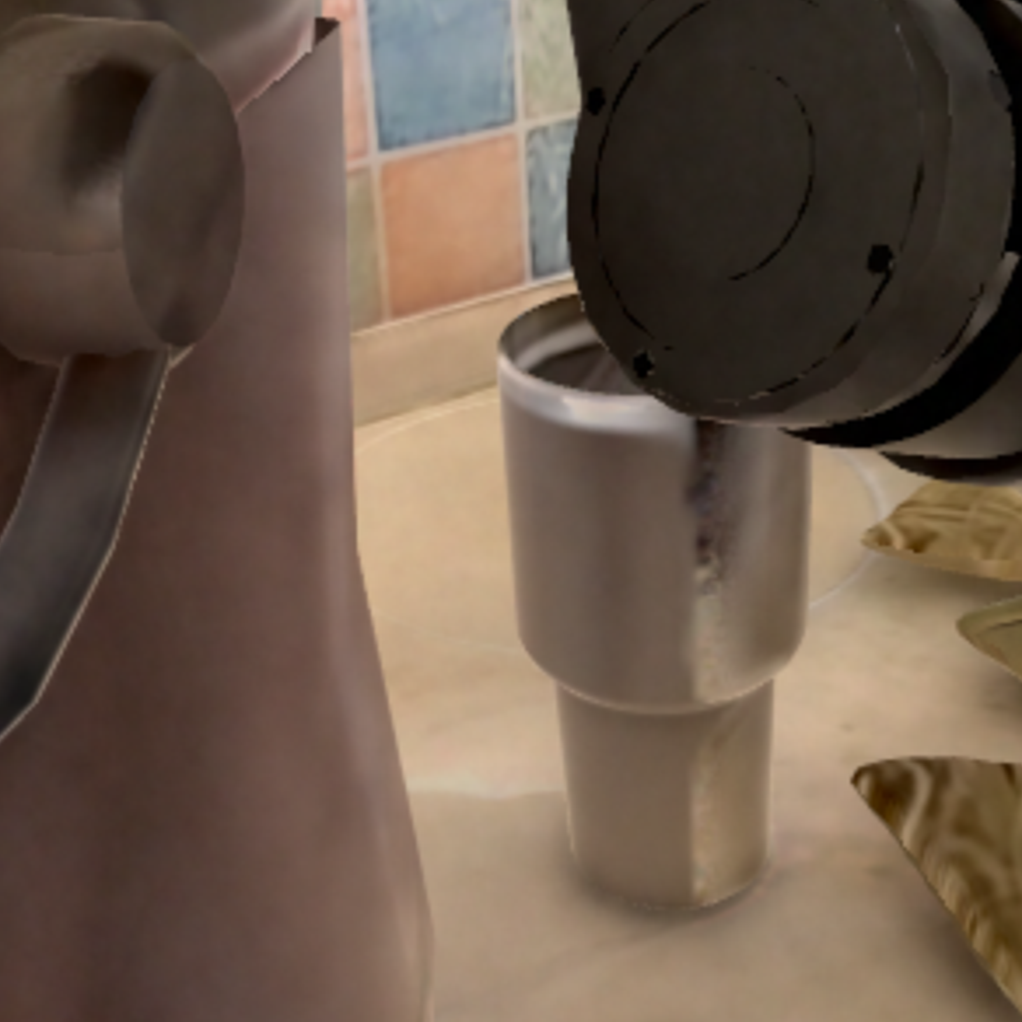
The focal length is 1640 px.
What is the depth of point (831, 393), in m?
0.206
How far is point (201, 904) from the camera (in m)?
0.263
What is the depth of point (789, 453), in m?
0.483
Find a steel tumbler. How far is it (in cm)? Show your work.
Pixel: (659, 761)
Opposite edges: (515, 610), (807, 589)
Span in the image = sqrt((807 - 515)^2 + (610 - 589)^2) = 293 px
Physical span: about 9.2 cm
Distance from the camera = focal length * physical span / span in the image = 1640 * 9.2 / 293 = 51.5 cm
